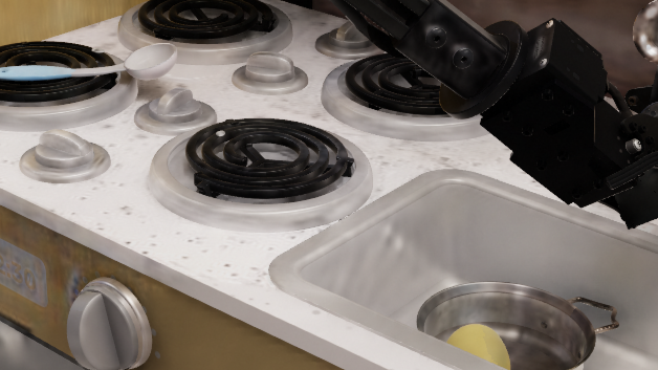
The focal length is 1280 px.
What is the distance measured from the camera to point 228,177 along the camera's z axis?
29.06 inches

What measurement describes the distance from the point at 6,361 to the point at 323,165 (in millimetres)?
246

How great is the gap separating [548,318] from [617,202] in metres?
0.150

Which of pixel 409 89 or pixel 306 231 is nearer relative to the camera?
pixel 306 231

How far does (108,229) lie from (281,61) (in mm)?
241

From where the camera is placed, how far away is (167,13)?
1.026 meters

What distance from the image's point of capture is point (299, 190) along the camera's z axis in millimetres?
730

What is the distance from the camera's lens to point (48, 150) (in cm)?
77.6

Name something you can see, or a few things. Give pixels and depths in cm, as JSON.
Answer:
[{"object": "blue-handled ladle", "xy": [163, 59], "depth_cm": 88.5}, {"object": "control knob", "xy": [113, 347], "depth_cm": 71.8}, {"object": "hob knob", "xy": [284, 67], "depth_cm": 91.0}]

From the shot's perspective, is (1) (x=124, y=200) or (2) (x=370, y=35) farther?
(1) (x=124, y=200)

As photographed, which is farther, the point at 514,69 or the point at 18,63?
the point at 18,63

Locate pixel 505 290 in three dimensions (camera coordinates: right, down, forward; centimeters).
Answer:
(10.2, 6.1, 74.4)

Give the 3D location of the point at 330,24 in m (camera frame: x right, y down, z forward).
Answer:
(0.001, -0.130, 1.037)

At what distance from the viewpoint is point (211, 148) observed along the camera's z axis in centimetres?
77.1

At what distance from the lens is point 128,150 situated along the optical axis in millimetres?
808

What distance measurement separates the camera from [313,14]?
3.473ft

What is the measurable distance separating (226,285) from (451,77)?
195 millimetres

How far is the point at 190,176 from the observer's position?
763 mm
